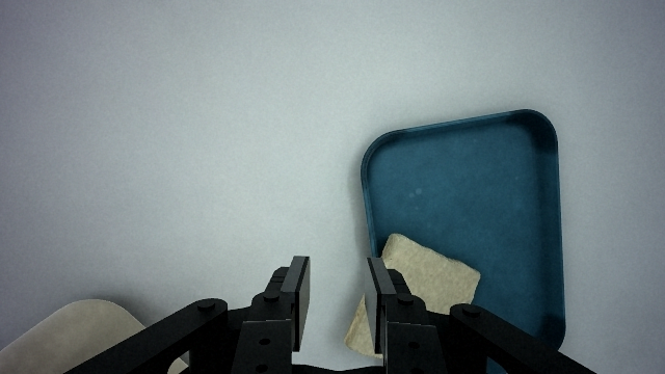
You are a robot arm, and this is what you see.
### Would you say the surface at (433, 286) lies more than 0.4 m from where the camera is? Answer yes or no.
no

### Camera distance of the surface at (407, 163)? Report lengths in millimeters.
289 mm

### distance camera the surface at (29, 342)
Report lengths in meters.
0.19 m

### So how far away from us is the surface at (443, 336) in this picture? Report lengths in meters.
0.10 m

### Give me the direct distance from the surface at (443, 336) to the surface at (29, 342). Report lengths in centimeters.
22 cm

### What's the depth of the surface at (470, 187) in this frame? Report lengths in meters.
0.30 m

